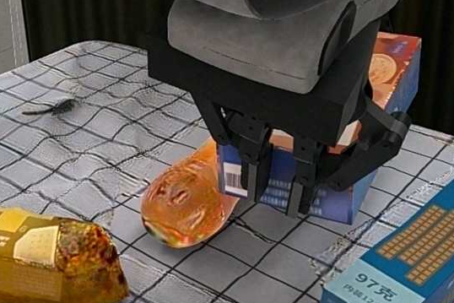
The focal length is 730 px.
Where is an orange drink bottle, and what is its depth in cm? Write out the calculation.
Position in the image: (198, 213)
Endpoints: (168, 168), (215, 232)
Span in pixels = sqrt((215 - 168)^2 + (232 - 168)^2) = 79 px
True span ≈ 6.3 cm
Depth = focal length * true span / span in pixels = 730 * 6.3 / 79 = 58.2 cm
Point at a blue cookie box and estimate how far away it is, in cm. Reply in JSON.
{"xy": [419, 265], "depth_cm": 48.9}
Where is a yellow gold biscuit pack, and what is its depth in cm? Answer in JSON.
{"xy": [79, 251], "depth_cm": 51.2}
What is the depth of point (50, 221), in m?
0.537
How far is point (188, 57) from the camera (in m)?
0.313
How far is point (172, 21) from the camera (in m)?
0.293
